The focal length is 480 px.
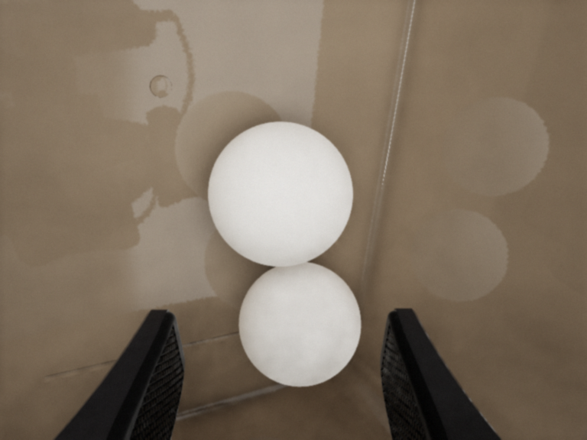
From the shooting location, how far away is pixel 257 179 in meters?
0.116

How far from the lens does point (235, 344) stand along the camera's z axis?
0.591 feet

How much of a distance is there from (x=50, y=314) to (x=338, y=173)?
3.75 inches

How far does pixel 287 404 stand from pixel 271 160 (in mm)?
119

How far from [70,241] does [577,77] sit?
5.55 inches

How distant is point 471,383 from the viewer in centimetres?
16.5

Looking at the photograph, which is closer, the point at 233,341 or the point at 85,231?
the point at 85,231

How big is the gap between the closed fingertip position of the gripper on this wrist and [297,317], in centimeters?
1.9

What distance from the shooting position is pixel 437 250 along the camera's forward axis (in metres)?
0.165

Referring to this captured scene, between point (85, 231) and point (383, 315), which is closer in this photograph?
point (85, 231)

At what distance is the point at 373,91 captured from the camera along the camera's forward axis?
159 millimetres

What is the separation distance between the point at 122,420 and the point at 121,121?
7.6cm

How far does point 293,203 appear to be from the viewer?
11.6 cm

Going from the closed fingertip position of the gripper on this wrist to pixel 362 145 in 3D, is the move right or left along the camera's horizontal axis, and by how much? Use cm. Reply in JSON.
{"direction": "right", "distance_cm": 2.7}

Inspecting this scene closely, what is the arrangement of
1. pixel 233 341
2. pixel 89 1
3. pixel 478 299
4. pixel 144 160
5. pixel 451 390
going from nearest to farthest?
pixel 451 390
pixel 89 1
pixel 144 160
pixel 478 299
pixel 233 341

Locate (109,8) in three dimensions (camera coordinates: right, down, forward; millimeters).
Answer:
(-44, -51, 116)

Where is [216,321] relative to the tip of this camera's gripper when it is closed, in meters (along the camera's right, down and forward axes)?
(-0.025, 0.007, 0.049)

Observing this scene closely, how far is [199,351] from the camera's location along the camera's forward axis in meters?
0.174

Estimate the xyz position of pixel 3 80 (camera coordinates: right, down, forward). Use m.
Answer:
(-0.068, -0.033, 0.113)

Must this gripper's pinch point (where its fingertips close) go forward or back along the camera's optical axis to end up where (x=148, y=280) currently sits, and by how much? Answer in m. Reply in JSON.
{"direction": "forward", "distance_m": 0.030}

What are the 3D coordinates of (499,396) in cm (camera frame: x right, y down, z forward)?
(6.7, 5.8, 15.7)

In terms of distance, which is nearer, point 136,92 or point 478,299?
point 136,92

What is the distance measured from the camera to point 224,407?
0.623 ft

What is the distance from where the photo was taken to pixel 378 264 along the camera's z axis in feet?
0.619

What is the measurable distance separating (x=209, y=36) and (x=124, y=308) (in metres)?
0.087

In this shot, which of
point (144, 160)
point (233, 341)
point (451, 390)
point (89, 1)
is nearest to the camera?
point (451, 390)

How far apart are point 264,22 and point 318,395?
147 millimetres
